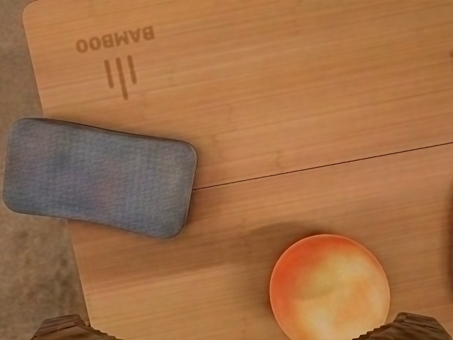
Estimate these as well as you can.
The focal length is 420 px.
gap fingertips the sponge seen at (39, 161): 15.8cm
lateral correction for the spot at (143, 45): left
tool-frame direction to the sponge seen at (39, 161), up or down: up
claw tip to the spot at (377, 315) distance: 9.0cm
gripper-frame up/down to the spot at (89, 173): up 6.1cm
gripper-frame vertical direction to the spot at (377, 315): down
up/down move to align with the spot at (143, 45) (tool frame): up 14.6cm
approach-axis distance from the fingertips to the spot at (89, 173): 7.5cm
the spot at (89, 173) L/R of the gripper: left
